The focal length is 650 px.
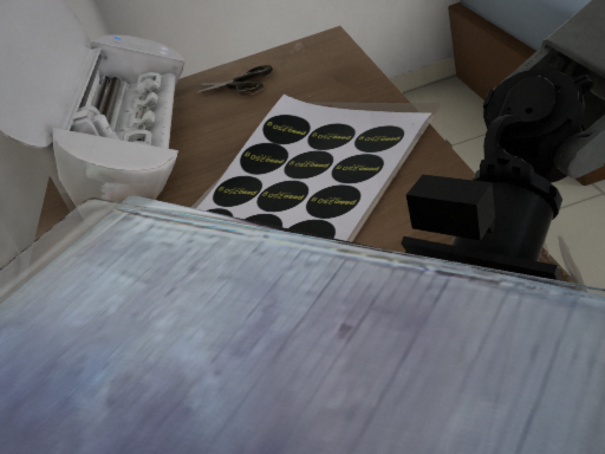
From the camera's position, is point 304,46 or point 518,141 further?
point 304,46

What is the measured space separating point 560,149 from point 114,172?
1.554 feet

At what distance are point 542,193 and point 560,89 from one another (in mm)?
77

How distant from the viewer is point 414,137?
2.504ft

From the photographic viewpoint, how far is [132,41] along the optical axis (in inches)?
41.62

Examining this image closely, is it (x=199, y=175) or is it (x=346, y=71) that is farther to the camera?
(x=346, y=71)

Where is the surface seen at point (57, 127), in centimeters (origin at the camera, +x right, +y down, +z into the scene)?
(-29.5, -12.0, 78.5)

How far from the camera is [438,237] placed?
620mm

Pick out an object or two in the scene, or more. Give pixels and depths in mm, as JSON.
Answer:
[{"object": "white paper", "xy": [208, 214], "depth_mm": 371}, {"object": "black handled scissors", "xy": [238, 84], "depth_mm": 1023}]

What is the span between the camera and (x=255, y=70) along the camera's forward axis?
3.480 ft

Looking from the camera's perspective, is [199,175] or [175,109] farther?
[175,109]

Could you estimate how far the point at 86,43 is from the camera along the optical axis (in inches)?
40.17

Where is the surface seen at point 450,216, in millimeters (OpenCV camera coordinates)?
(82, -6, 362)

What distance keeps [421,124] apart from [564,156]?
0.346 meters

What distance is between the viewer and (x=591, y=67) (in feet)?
1.496

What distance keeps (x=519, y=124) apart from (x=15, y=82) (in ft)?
1.933

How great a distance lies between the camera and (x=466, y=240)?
0.428m

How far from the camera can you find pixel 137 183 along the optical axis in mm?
744
